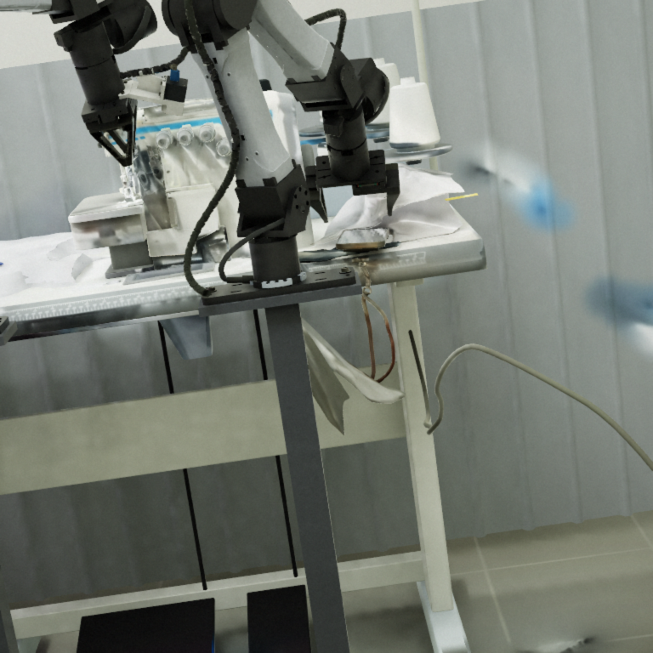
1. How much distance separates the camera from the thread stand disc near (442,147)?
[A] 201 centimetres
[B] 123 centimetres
A
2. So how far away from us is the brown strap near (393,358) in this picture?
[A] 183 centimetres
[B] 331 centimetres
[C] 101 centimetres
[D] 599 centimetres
A
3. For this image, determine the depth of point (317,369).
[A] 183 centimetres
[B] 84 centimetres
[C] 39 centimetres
A
